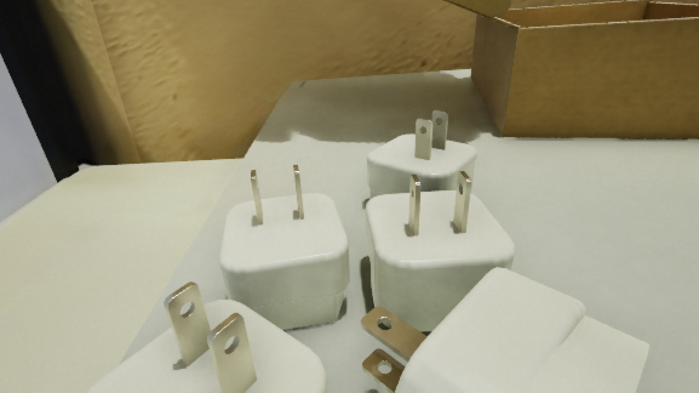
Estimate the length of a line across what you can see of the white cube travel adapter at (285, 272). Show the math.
True size ≈ 4.1 cm
Endpoints: (277, 197), (292, 328)
Size in the image = √((292 − 277)² + (328 − 197)²) = 132 px
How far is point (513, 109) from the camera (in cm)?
21.1
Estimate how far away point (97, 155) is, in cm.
50.4
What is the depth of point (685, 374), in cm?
8.4
